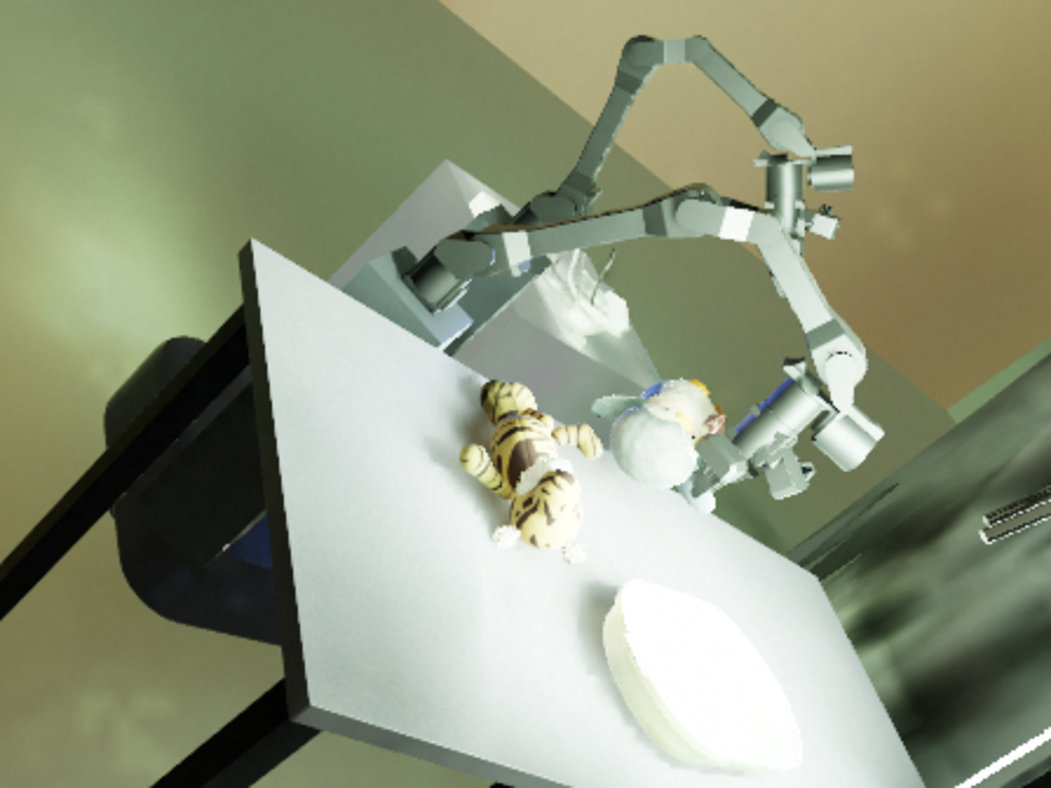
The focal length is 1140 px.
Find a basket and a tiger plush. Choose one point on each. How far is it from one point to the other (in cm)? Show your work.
Basket: pixel (676, 667), depth ≈ 133.2 cm
Tiger plush: pixel (517, 430), depth ≈ 127.1 cm
Offset in the image plane ≈ 33.5 cm
Depth offset = 133.2 - 127.1 = 6.1 cm
Total distance = sqrt(offset in the image plane^2 + depth offset^2) = sqrt(33.5^2 + 6.1^2) = 34.1 cm
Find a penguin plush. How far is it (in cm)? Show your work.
Location: (648, 428)
Edge pixels: (647, 388), (703, 513)
Size in pixels = sqrt((703 - 647)^2 + (513 - 388)^2) = 137 px
Physical size ≈ 18.2 cm
Depth = focal length * physical size / size in pixels = 1140 * 18.2 / 137 = 151.4 cm
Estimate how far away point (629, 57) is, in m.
1.77
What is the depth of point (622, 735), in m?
1.15
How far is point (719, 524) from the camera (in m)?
1.77
